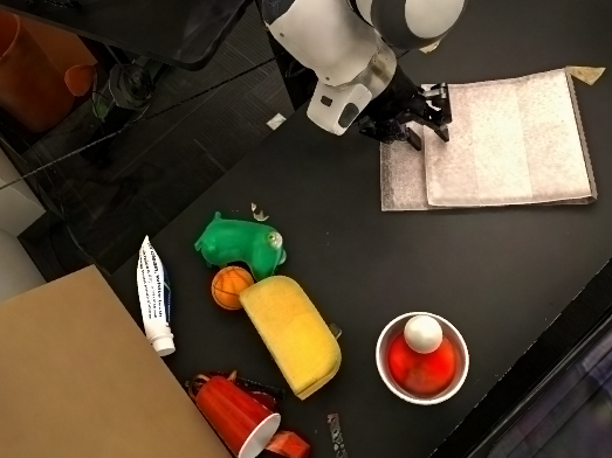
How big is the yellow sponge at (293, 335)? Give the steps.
Real size ≈ 14.9 cm
Edges: (259, 281), (325, 384)
Size in pixels = √((325 − 259)² + (384 − 281)²) = 122 px
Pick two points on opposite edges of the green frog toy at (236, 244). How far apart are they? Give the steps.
Real size ≈ 12.3 cm
Edges: (202, 234), (284, 260)
Size in pixels = √((284 − 202)² + (260 − 234)²) = 86 px
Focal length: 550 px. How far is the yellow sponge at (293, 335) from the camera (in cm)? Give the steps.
Distance from the camera = focal length × real size ÷ size in pixels = 550 × 14.9 ÷ 122 = 67.2 cm
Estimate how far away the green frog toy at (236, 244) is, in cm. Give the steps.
Distance from the camera = focal length × real size ÷ size in pixels = 550 × 12.3 ÷ 86 = 78.7 cm
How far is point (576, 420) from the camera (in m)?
0.536
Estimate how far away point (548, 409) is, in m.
0.544
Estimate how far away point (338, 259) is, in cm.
78.7
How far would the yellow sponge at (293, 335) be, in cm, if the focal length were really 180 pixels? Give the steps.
Distance from the camera = focal length × real size ÷ size in pixels = 180 × 14.9 ÷ 122 = 22.0 cm
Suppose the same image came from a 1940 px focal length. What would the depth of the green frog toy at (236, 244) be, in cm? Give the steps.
Distance from the camera = focal length × real size ÷ size in pixels = 1940 × 12.3 ÷ 86 = 277.5 cm
